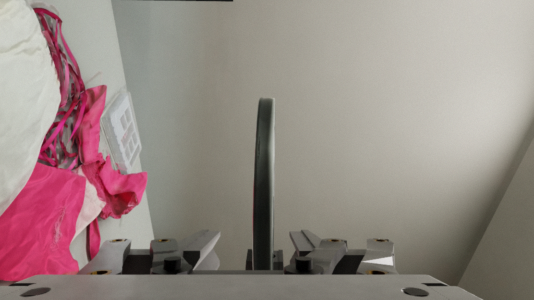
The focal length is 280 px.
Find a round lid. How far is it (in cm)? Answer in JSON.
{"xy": [265, 253], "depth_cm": 20.3}
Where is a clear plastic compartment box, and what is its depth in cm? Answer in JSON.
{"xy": [120, 109], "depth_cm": 55.9}
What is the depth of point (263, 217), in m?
0.20
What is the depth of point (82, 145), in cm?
44.5
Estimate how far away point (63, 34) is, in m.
0.41
